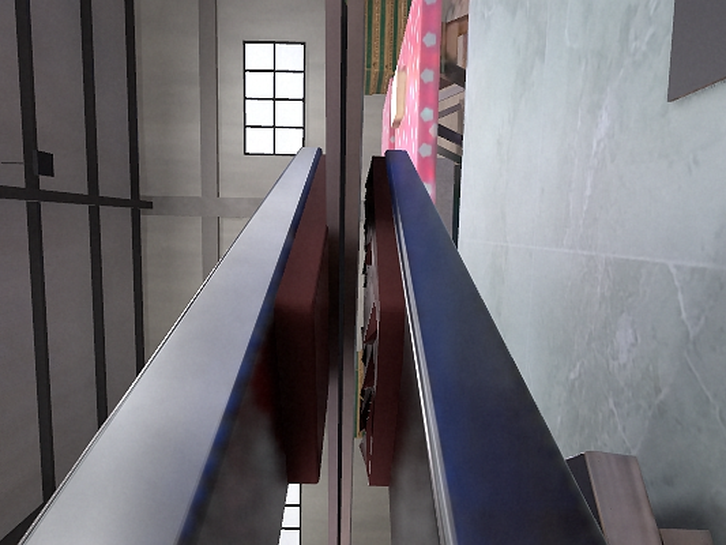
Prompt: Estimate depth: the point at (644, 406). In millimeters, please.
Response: 396 mm

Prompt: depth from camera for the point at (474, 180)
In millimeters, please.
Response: 990 mm

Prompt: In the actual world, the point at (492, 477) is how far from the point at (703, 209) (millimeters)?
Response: 402 mm

